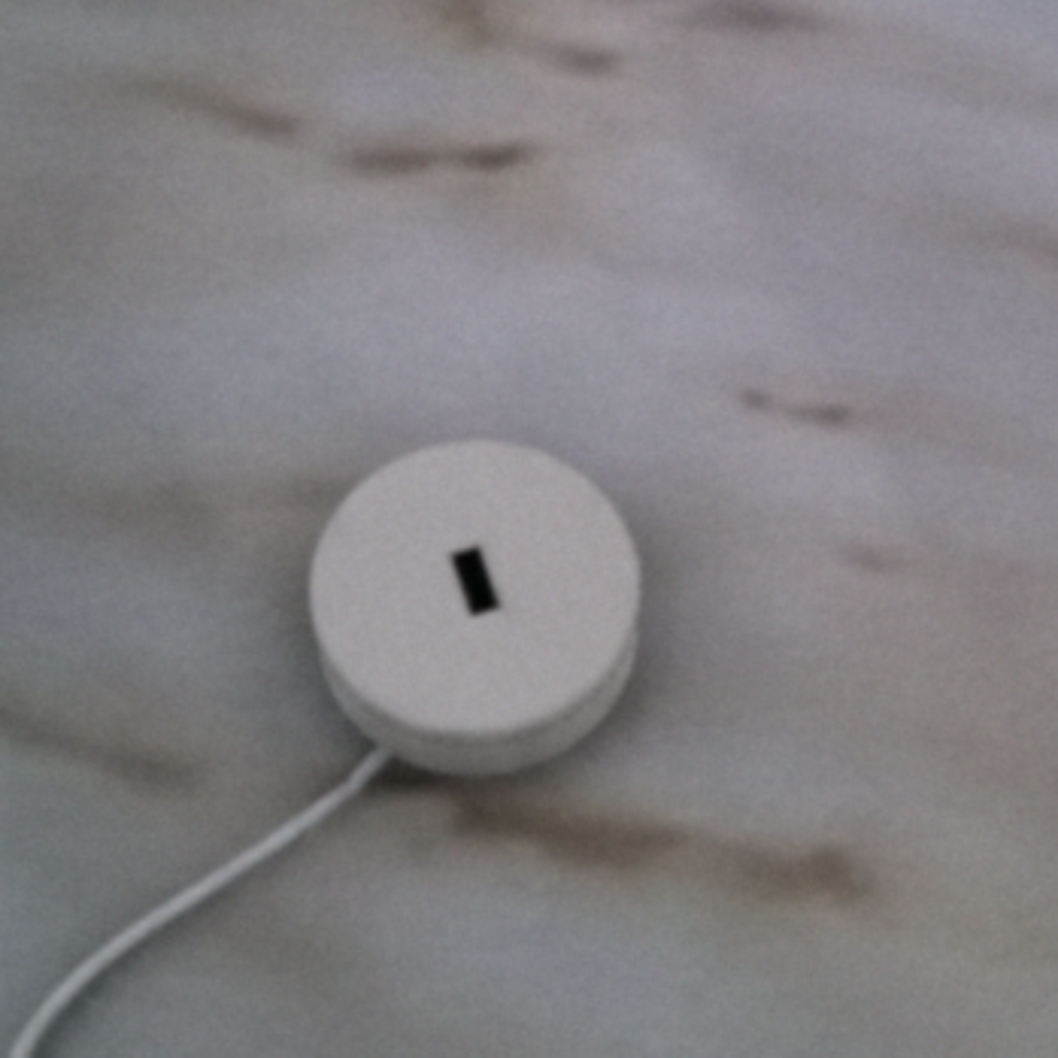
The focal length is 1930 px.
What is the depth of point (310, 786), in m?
0.349
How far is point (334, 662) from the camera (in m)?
0.337
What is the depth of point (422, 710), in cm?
33.3
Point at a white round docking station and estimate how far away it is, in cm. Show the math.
Position in the image: (483, 647)
Endpoints: (474, 439), (474, 776)
Span in the image = 776 - 439 = 337 px
Actual span ≈ 6.2 cm
Depth = focal length · actual span / span in the image = 1930 · 6.2 / 337 = 35.5 cm
